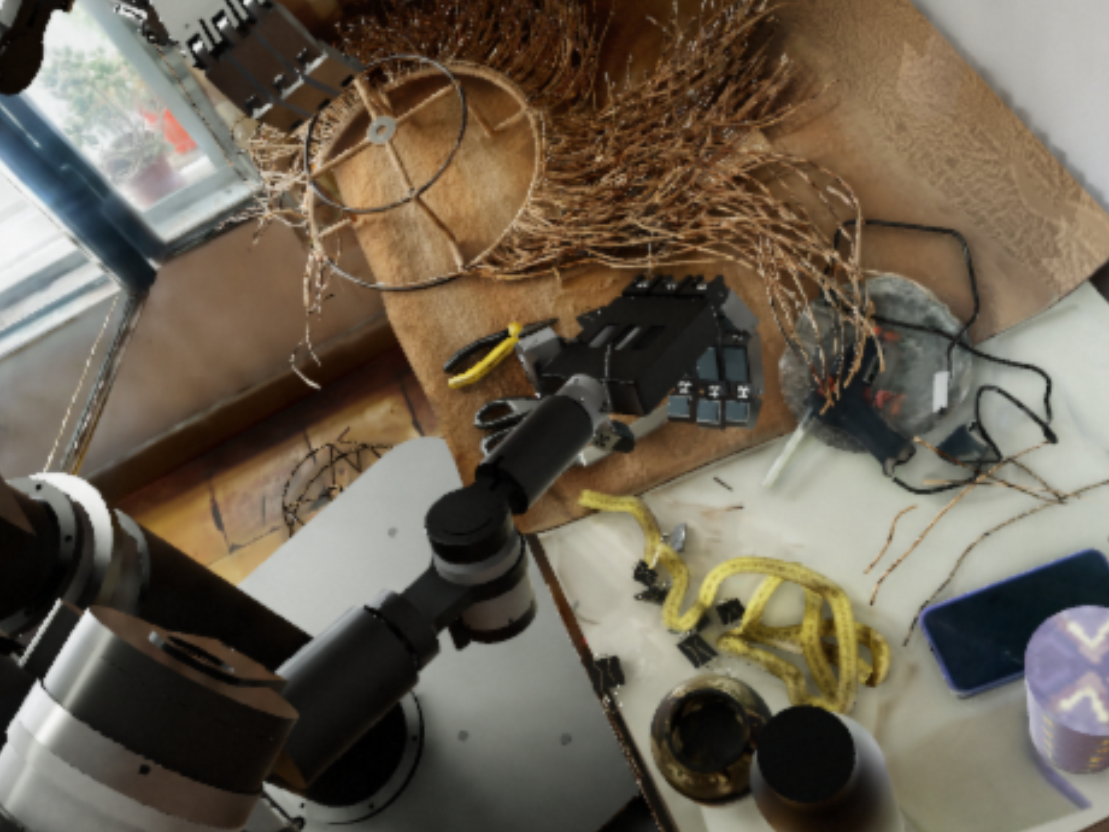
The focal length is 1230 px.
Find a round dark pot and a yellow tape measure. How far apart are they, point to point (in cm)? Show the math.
Round dark pot: pixel (714, 748), depth ≈ 96.4 cm
Yellow tape measure: pixel (842, 690), depth ≈ 102.3 cm
Gap in the image plane ≈ 12.0 cm
Depth gap = 102.3 − 96.4 = 5.9 cm
Distance = √(gap in the image plane² + depth gap²) = √(12.0² + 5.9²) = 13.4 cm
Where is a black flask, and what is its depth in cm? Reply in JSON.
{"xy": [823, 753], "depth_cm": 73.9}
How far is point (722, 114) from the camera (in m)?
1.303
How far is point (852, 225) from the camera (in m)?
1.233
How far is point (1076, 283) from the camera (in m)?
1.118
